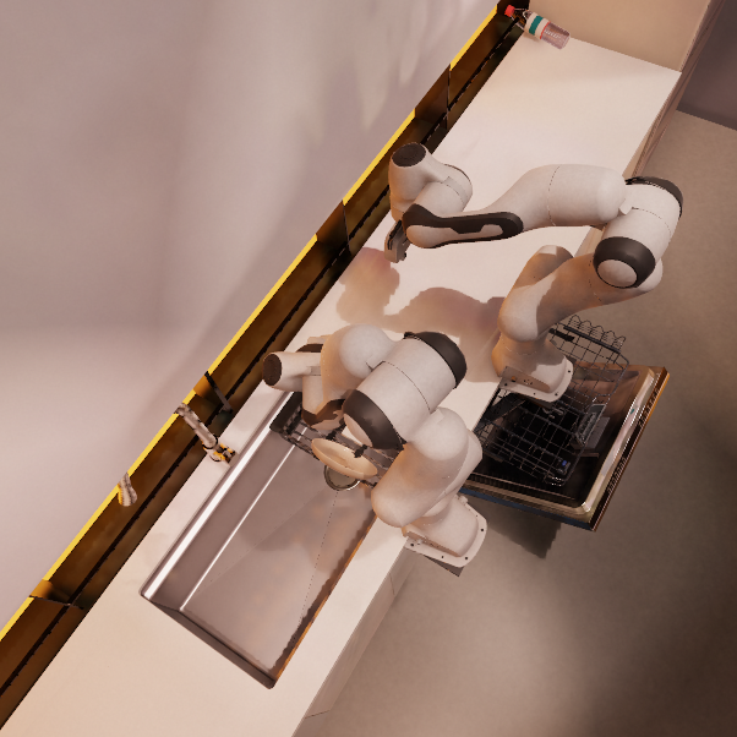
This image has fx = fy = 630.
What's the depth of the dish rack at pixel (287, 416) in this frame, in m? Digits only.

1.72

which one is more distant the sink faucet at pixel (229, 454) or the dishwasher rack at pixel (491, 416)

dishwasher rack

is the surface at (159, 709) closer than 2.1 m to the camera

Yes

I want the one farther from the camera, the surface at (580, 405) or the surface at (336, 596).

surface at (580, 405)

